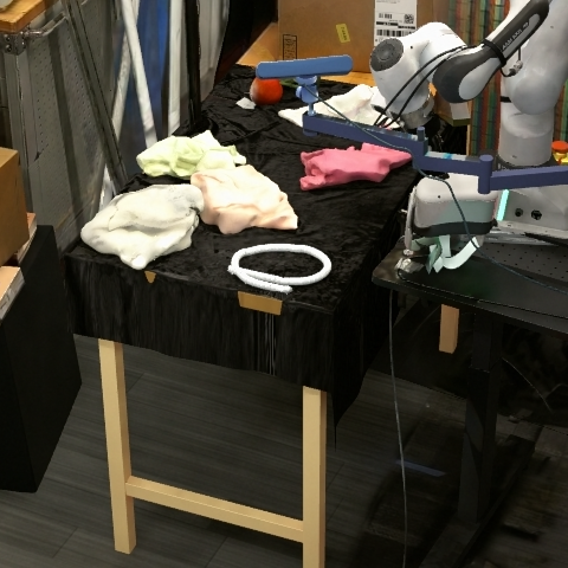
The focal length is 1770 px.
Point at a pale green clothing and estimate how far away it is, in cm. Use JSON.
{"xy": [187, 157], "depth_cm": 400.6}
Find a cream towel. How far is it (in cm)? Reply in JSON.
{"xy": [150, 234], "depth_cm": 375.7}
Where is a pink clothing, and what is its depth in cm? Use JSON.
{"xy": [376, 160], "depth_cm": 395.5}
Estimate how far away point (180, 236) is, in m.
3.733
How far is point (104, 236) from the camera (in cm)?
375.8
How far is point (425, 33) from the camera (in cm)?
331.1
